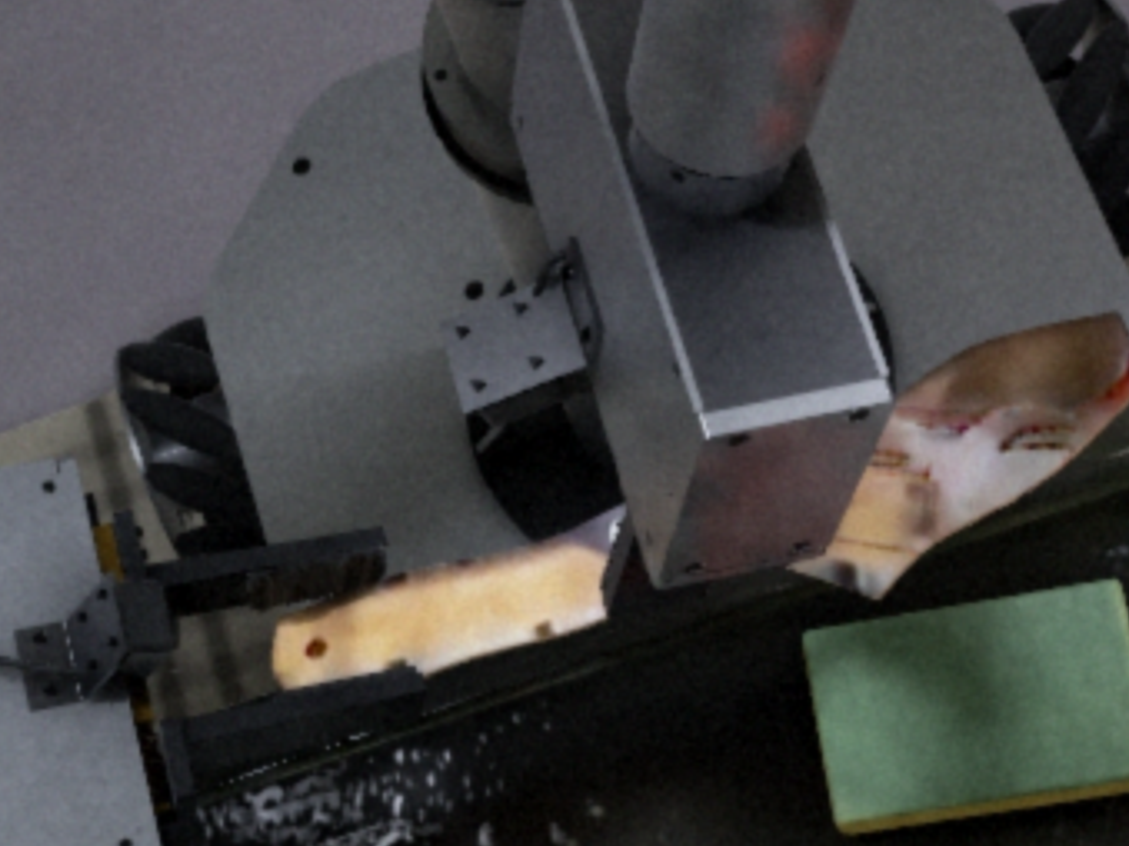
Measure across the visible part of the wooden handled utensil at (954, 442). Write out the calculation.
Actual span ≈ 4.8 cm
Opposite edges: (913, 383), (1002, 509)
Span in the image = √((1002 - 913)² + (509 - 383)²) = 154 px
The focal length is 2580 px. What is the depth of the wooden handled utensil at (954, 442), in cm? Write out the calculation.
Distance from the camera = focal length · actual span / span in the image = 2580 · 4.8 / 154 = 80.4 cm
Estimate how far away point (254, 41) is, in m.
2.063
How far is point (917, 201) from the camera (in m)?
1.521
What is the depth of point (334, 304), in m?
1.606
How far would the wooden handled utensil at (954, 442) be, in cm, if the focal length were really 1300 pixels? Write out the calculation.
Distance from the camera = focal length · actual span / span in the image = 1300 · 4.8 / 154 = 40.5 cm
